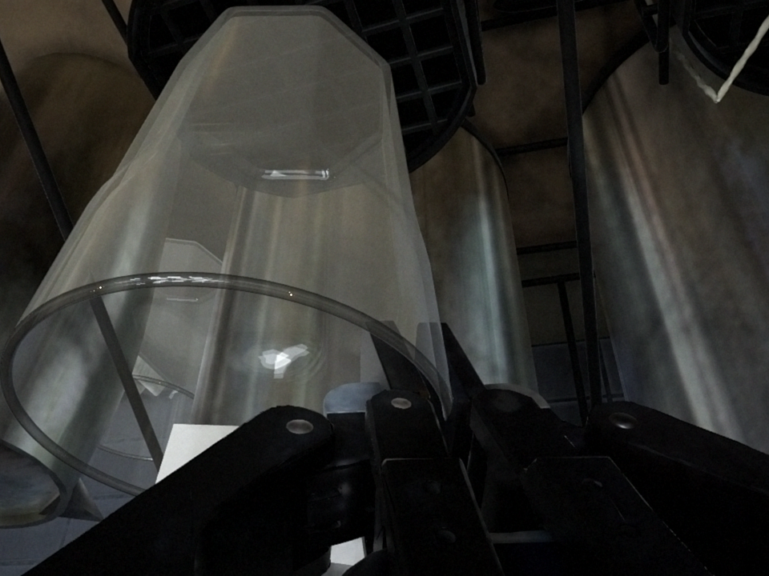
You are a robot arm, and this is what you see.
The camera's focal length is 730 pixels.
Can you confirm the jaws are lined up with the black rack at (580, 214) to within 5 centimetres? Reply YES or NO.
NO.

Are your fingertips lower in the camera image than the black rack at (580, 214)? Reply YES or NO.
YES.

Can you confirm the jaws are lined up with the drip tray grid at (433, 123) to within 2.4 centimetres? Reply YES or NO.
NO.

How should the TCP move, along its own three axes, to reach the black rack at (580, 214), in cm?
You'd move 7.5 centimetres right, 1.6 centimetres up and 7.6 centimetres forward.

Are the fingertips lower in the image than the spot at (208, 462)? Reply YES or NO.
NO.

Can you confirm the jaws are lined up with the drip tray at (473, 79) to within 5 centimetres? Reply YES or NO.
NO.

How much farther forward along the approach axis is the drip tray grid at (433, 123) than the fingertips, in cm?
Still 10.1 centimetres.

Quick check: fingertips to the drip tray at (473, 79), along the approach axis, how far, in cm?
8.4 centimetres from the fingertips.

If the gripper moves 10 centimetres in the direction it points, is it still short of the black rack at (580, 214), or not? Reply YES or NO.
NO.

